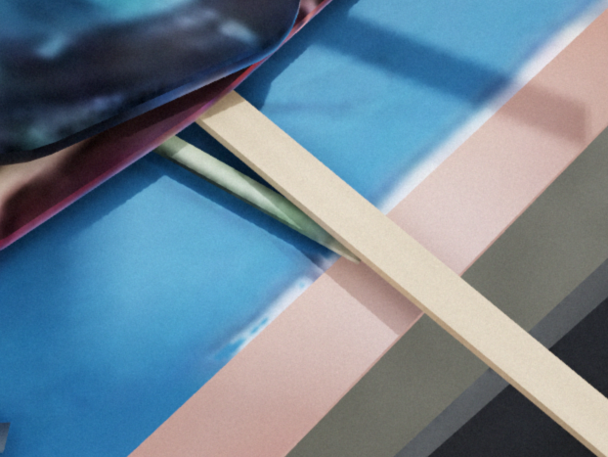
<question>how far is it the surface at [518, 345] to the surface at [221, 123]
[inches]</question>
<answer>Around 2.1 inches, point to point.</answer>
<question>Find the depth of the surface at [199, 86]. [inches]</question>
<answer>Maybe 9.0 inches.</answer>
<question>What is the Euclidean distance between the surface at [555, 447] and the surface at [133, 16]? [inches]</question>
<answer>Best guess: 16.7 inches.</answer>
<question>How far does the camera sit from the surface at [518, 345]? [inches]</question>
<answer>That's 9.1 inches.</answer>
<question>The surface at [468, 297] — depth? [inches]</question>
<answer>Approximately 9.1 inches.</answer>
